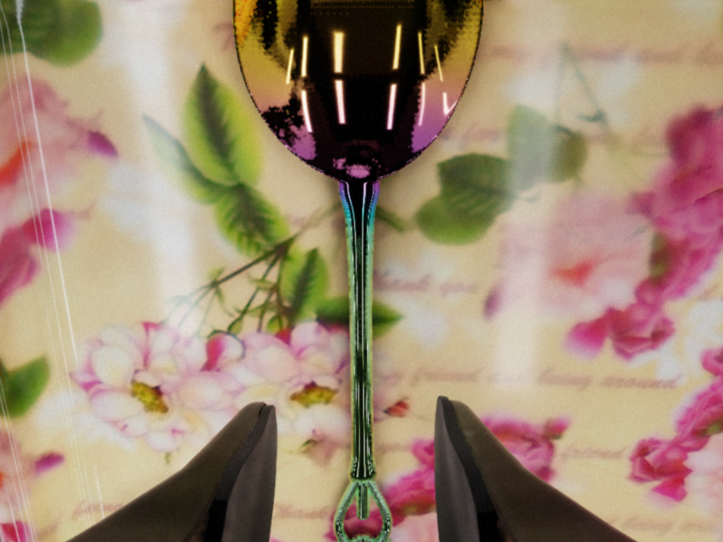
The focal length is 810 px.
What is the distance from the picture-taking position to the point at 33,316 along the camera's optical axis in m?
0.176

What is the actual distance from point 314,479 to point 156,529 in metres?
0.116

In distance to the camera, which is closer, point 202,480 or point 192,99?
point 202,480

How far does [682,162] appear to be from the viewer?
16.3 centimetres

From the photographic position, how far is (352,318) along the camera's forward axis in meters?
0.174

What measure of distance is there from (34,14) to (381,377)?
10.4 cm

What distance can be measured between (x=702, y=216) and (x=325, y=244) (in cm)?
7.8

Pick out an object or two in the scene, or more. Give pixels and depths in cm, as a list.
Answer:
- spoon (349, 99): 15.6 cm

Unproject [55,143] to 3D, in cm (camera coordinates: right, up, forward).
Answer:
(-6.1, 2.6, 16.2)

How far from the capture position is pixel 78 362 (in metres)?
0.186

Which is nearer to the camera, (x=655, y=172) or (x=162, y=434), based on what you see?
(x=655, y=172)

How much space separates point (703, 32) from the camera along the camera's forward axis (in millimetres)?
151

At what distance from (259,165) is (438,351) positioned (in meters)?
0.059

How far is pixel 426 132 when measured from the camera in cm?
15.6

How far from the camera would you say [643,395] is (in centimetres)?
19.0

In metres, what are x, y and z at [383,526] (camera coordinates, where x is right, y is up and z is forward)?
(0.006, -0.064, 0.206)

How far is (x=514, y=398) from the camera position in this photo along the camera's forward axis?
190mm

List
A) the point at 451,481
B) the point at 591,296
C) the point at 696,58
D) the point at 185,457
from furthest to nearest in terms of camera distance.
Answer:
the point at 185,457 > the point at 591,296 > the point at 696,58 > the point at 451,481
